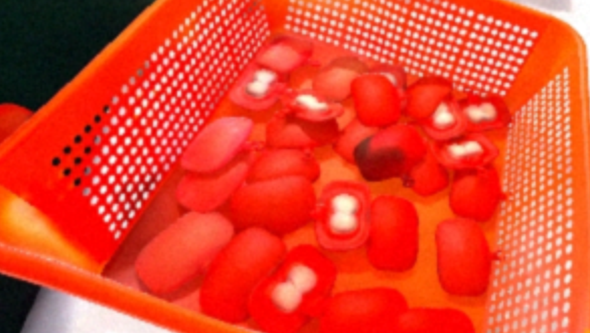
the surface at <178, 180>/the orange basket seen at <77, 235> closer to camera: the orange basket seen at <77, 235>
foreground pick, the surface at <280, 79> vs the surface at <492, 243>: the surface at <492, 243>
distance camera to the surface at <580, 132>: 25.2 cm
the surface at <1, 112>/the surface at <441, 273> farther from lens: the surface at <1, 112>
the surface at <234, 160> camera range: 33.0 cm
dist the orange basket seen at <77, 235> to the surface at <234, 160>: 9.4 cm
